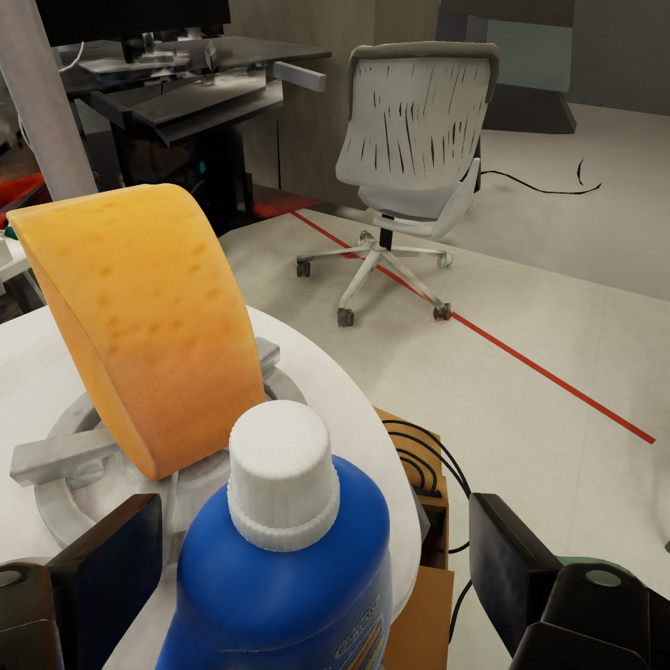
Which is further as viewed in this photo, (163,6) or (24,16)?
(163,6)

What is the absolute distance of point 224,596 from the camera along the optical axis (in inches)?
3.91

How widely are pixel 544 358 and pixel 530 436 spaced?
0.373 metres

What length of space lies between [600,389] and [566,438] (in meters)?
0.268

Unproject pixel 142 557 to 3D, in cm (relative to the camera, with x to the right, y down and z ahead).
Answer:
(-4.2, 4.8, 10.4)

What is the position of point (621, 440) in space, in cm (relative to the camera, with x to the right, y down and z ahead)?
(82.6, 30.4, 138.3)

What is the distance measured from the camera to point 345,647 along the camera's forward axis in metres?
0.121

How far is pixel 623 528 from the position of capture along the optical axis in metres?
1.174

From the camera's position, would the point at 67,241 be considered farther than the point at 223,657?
Yes

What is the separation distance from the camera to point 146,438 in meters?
0.149

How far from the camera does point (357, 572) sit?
108 millimetres

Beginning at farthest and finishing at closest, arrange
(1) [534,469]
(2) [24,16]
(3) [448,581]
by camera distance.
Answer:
(1) [534,469]
(3) [448,581]
(2) [24,16]

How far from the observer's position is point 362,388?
4.995ft

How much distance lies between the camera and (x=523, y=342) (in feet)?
5.622

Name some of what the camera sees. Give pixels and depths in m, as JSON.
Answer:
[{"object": "orange wedge", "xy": [167, 361], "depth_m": 0.143}]

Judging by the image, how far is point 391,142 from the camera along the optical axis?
126.1 cm

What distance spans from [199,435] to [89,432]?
0.092 meters

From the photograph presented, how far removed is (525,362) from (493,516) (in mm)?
1652
